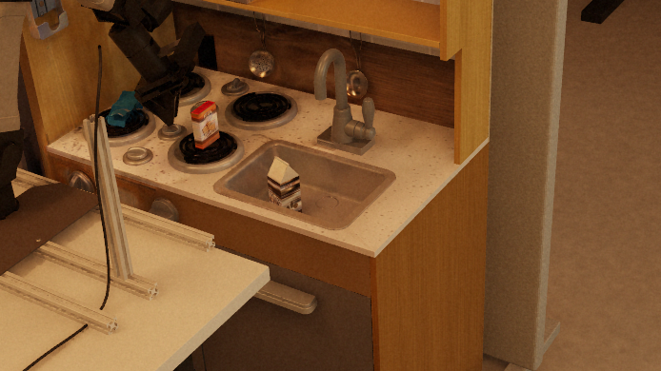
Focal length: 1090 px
the slotted skimmer at pixel x=265, y=66 distance to camera = 208 centimeters.
the spot at x=340, y=360 distance to camera = 180 centimeters.
the tap spout at pixel x=322, y=74 distance to camera = 176 centimeters.
the spot at x=566, y=102 distance to camera = 324 centimeters.
